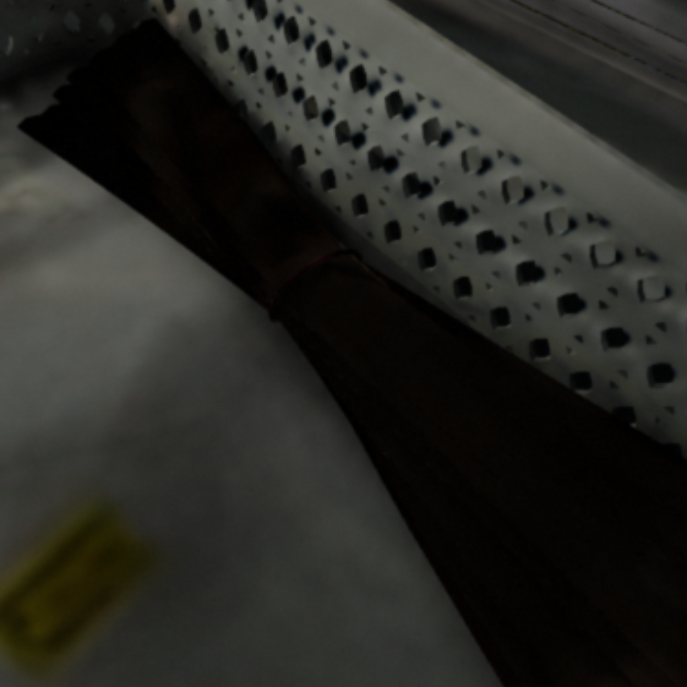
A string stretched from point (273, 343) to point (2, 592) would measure 8.9 cm.
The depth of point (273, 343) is 23.8 cm.
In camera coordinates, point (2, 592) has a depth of 19.5 cm.
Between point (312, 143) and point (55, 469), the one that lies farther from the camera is point (312, 143).
